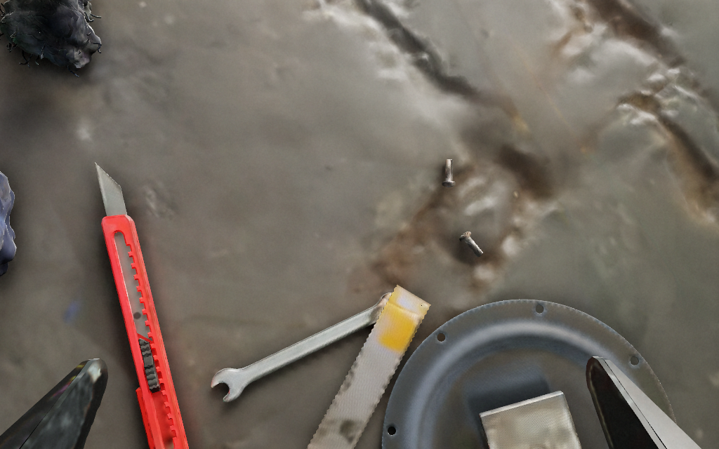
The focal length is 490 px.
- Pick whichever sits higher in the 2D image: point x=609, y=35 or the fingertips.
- Point x=609, y=35.
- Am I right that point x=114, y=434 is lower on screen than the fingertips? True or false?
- True.
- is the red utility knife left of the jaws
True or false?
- True.
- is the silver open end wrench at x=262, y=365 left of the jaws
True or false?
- True.
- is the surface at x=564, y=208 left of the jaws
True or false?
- False.
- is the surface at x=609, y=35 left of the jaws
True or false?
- False.
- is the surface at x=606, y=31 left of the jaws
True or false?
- False.
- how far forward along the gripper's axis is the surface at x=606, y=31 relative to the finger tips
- Approx. 21.9 cm.
